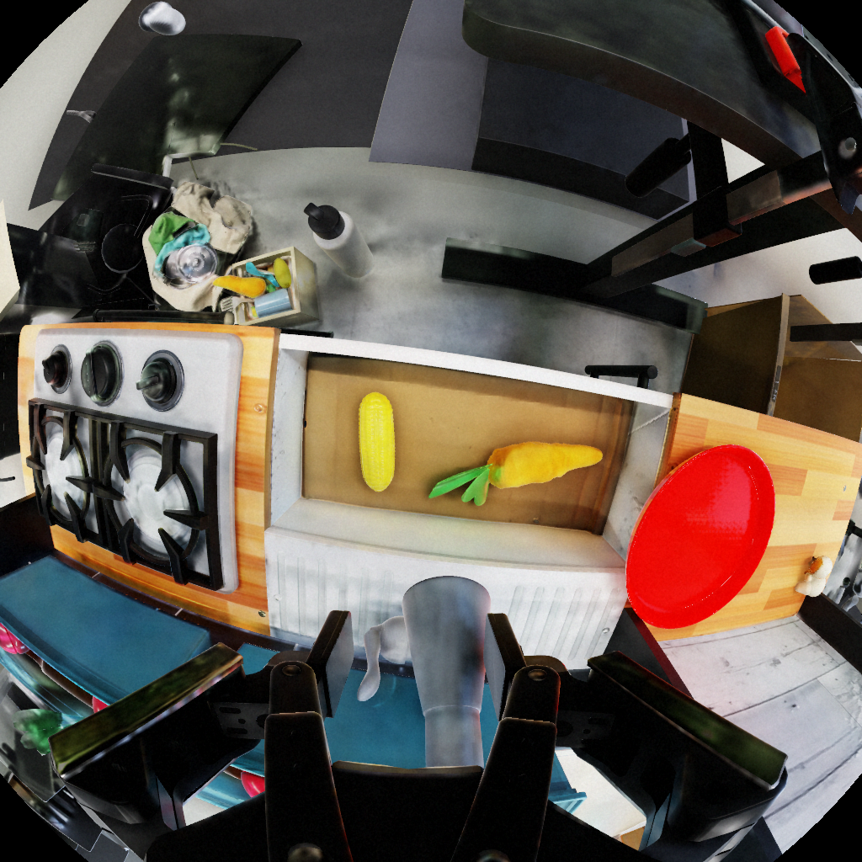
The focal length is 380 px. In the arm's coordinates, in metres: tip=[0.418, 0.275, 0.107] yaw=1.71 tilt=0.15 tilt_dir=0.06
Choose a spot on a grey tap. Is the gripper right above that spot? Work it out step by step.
Grey tap: at (433, 606)
Where the gripper would land: (418, 618)
Offset right in the picture ≈ 0.006 m
Offset up in the picture ≈ 0.005 m
Picture right, in the arm's axes = (cos(yaw), sin(yaw)) = (cos(1.71), sin(1.71)) = (-0.139, 0.990)
Picture up, in the arm's axes = (-sin(yaw), cos(yaw)) = (-0.990, -0.139)
Move = offset right * picture right + offset up * picture up = 0.006 * (-0.139, 0.990) + 0.005 * (-0.990, -0.139) = (-0.006, 0.005) m
Target = tip + move = (0.418, 0.275) + (-0.006, 0.005) = (0.412, 0.280) m
Length of the move = sqrt((-0.006)^2 + 0.005^2) = 0.008 m
Lined up (within 0.02 m)? 0.008 < 0.02, so yes
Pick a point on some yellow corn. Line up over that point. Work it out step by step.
Yellow corn: at (369, 431)
Where the gripper would land: (418, 618)
Offset right in the picture ≈ -0.050 m
Offset up in the picture ≈ 0.040 m
Picture right, in the arm's axes = (cos(yaw), sin(yaw)) = (cos(1.71), sin(1.71)) = (-0.139, 0.990)
Picture up, in the arm's axes = (-sin(yaw), cos(yaw)) = (-0.990, -0.139)
Move = offset right * picture right + offset up * picture up = -0.050 * (-0.139, 0.990) + 0.040 * (-0.990, -0.139) = (-0.033, -0.055) m
Target = tip + move = (0.418, 0.275) + (-0.033, -0.055) = (0.385, 0.220) m
Length of the move = sqrt((-0.033)^2 + (-0.055)^2) = 0.064 m
Lined up before moving (within 0.02 m)? 0.064 >= 0.02, so no
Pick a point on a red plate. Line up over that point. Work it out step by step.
Red plate: at (720, 500)
Where the gripper would land: (418, 618)
Offset right in the picture ≈ 0.269 m
Offset up in the picture ≈ -0.014 m, after correcting for the viewing angle (in raw pixels, the point is above the landing spot)
Picture right, in the arm's axes = (cos(yaw), sin(yaw)) = (cos(1.71), sin(1.71)) = (-0.139, 0.990)
Picture up, in the arm's axes = (-sin(yaw), cos(yaw)) = (-0.990, -0.139)
Move = offset right * picture right + offset up * picture up = 0.269 * (-0.139, 0.990) + (-0.014) * (-0.990, -0.139) = (-0.024, 0.268) m
Target = tip + move = (0.418, 0.275) + (-0.024, 0.268) = (0.394, 0.543) m
Length of the move = sqrt((-0.024)^2 + 0.268^2) = 0.269 m
Lined up before moving (within 0.02 m)? 0.269 >= 0.02, so no
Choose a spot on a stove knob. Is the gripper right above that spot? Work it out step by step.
Stove knob: at (103, 359)
Where the gripper would land: (418, 618)
Offset right in the picture ≈ -0.275 m
Offset up in the picture ≈ 0.116 m
Picture right, in the arm's axes = (cos(yaw), sin(yaw)) = (cos(1.71), sin(1.71)) = (-0.139, 0.990)
Picture up, in the arm's axes = (-sin(yaw), cos(yaw)) = (-0.990, -0.139)
Move = offset right * picture right + offset up * picture up = -0.275 * (-0.139, 0.990) + 0.116 * (-0.990, -0.139) = (-0.077, -0.288) m
Target = tip + move = (0.418, 0.275) + (-0.077, -0.288) = (0.341, -0.013) m
Length of the move = sqrt((-0.077)^2 + (-0.288)^2) = 0.298 m
Lined up (within 0.02 m)? 0.298 >= 0.02, so no
